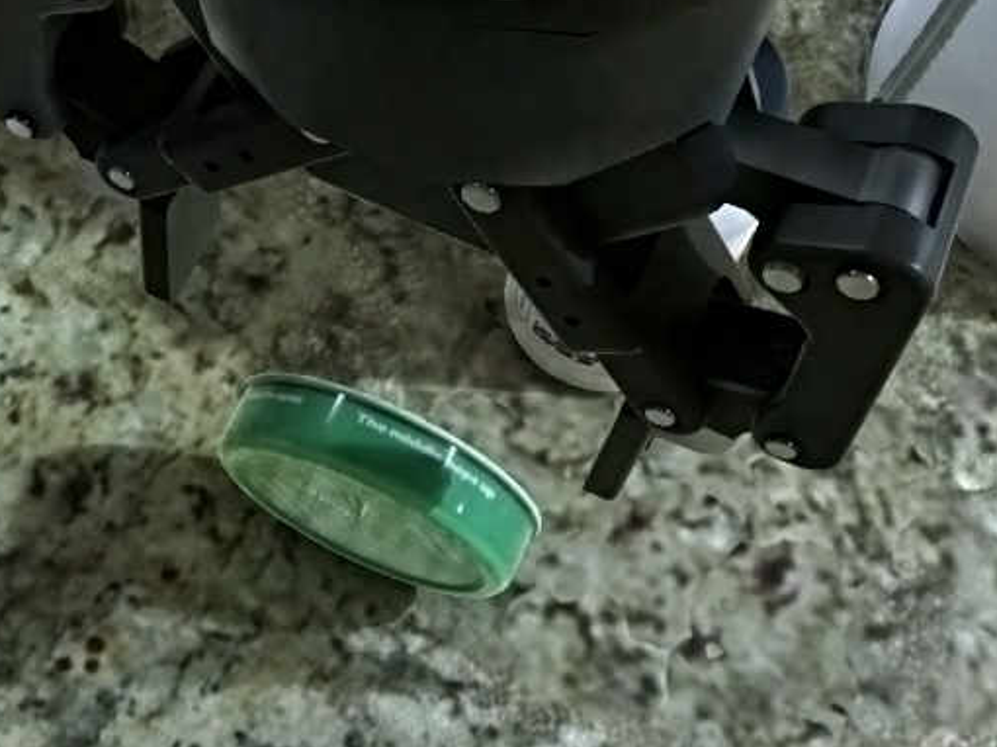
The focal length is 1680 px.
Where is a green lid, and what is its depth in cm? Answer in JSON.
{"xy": [315, 466], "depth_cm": 34.5}
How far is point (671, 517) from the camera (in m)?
0.41
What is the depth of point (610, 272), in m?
0.25
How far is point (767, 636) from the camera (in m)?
0.40
